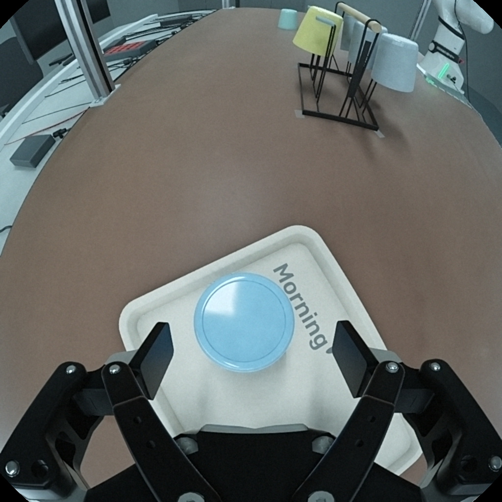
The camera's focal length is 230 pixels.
<question>Let's figure out how wide the blue cup at column 238, row 310 is. I need it in centimeters. Roughly is fine. Reply in plain English.</question>
<answer>Looks like 6 cm.</answer>
<question>Say the depth of the blue cup at column 238, row 310. I need it in centimeters. Roughly is fine. Reply in plain English.</question>
<answer>13 cm or so.</answer>
<question>Give me the depth of the black wire cup rack at column 361, row 67. I need it in centimeters. Roughly is fine. Reply in plain English.</question>
<answer>The black wire cup rack at column 361, row 67 sits about 22 cm away.</answer>
